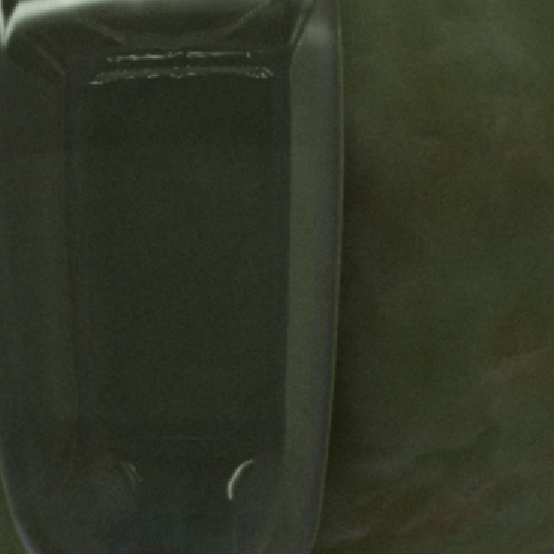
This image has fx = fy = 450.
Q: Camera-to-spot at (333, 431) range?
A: The scene depth at the spot at (333, 431) is 11.3cm.
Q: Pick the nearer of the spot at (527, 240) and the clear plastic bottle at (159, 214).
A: Between the spot at (527, 240) and the clear plastic bottle at (159, 214), the one that comes first in depth is the clear plastic bottle at (159, 214).
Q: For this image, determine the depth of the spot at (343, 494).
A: Measured from the camera, the spot at (343, 494) is 11.6cm away.
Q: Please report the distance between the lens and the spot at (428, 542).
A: The image puts the spot at (428, 542) at a depth of 12.3cm.
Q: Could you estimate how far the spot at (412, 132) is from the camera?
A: The spot at (412, 132) sits 10.6cm from the camera.
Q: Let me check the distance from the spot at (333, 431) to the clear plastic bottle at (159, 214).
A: The 3D distance between the spot at (333, 431) and the clear plastic bottle at (159, 214) comes to 8.5cm.
